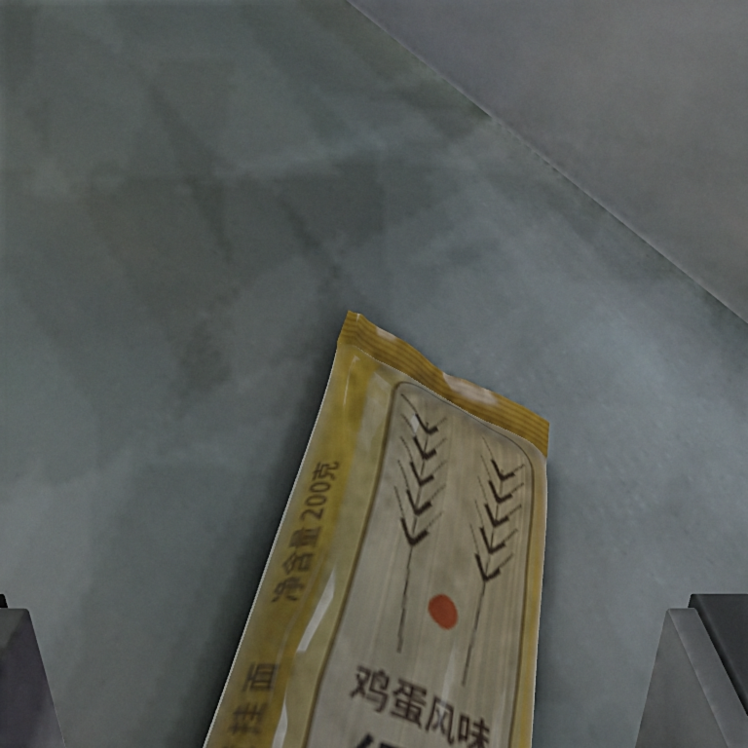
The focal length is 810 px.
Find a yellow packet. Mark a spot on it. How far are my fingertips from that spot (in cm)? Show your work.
Where the fingertips would meet: at (349, 689), depth ≈ 9.6 cm
Yellow packet: at (392, 537), depth ≈ 20.7 cm
Ahead = object depth − fingertip depth = 20.7 − 9.6 = 11.1 cm
Right of the fingertips ≈ 0.8 cm
Down from the fingertips ≈ 0.4 cm
Straight-line distance = √(ahead² + right² + down²) = √(11.1² + 0.8² + 0.4²) = 11.1 cm
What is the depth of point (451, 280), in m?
0.325
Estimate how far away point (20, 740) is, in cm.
8.8
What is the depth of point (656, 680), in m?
0.093
